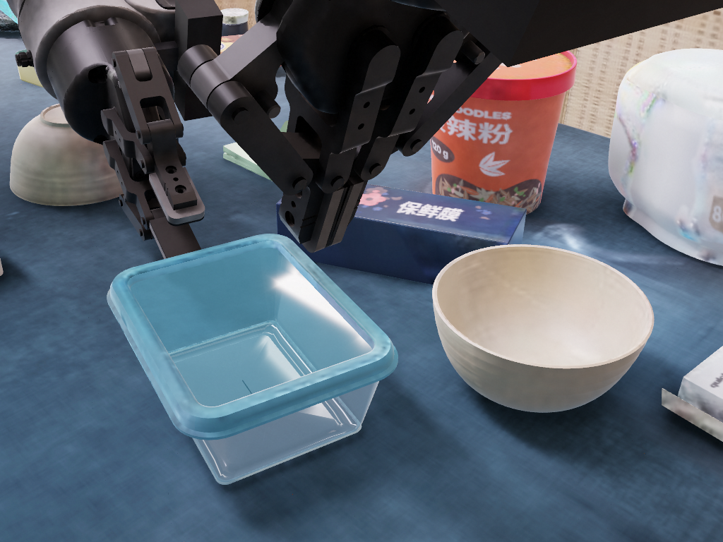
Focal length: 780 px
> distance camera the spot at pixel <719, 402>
416 mm from the camera.
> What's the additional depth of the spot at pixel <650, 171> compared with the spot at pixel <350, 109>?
Something like 334 mm.
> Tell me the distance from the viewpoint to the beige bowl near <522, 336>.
469 mm or so.
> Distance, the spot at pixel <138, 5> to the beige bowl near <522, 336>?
approx 339 mm
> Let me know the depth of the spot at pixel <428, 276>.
I'd say 528 mm.
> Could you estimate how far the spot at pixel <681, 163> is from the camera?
It's 545 mm away.
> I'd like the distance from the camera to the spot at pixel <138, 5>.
Somewhere near 533 mm.
